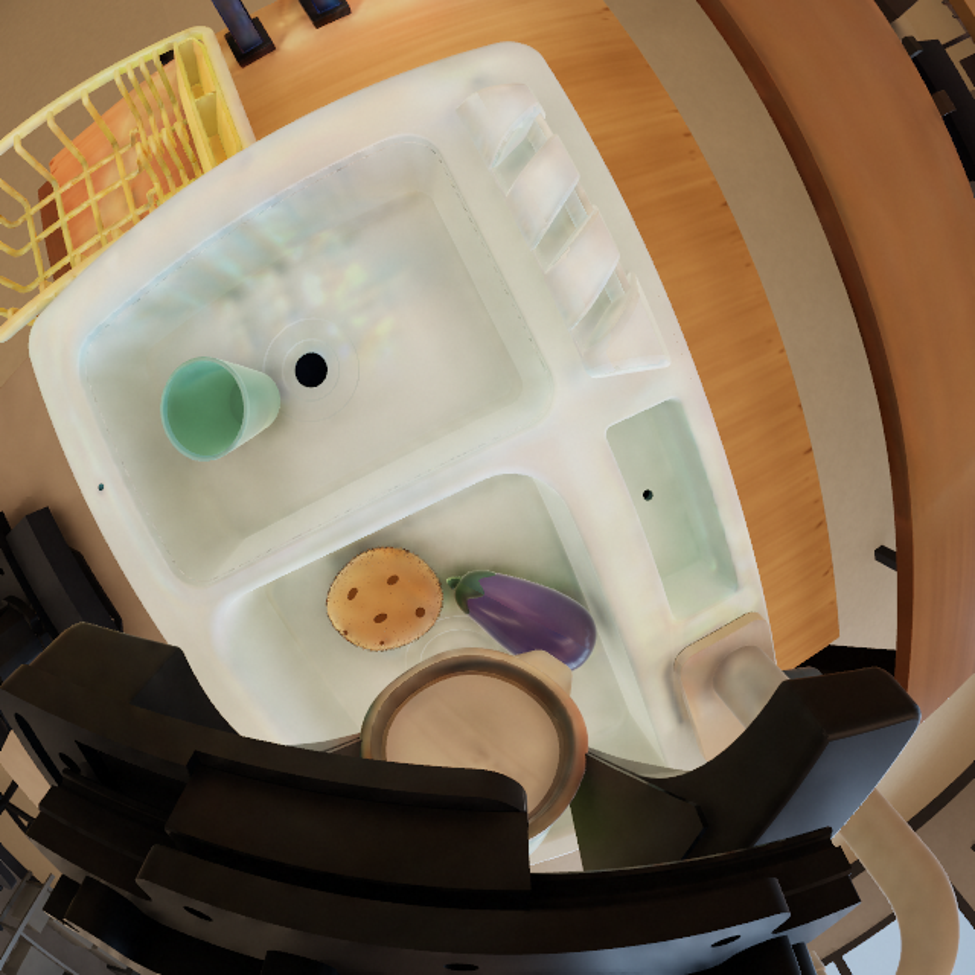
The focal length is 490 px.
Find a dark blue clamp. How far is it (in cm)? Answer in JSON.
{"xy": [247, 43], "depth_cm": 17.8}
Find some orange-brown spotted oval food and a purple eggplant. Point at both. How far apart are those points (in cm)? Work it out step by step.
Orange-brown spotted oval food: pixel (407, 602), depth ~ 21.4 cm
Purple eggplant: pixel (529, 628), depth ~ 21.7 cm
Gap in the image plane ~ 5.7 cm
Depth gap = 21.7 - 21.4 = 0.3 cm
Total distance = sqrt(gap in the image plane**2 + depth gap**2) = sqrt(5.7**2 + 0.3**2) = 5.7 cm
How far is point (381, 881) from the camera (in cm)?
2.6
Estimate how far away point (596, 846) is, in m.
0.100
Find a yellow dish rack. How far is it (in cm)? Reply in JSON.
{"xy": [198, 90], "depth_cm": 19.2}
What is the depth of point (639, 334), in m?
0.150
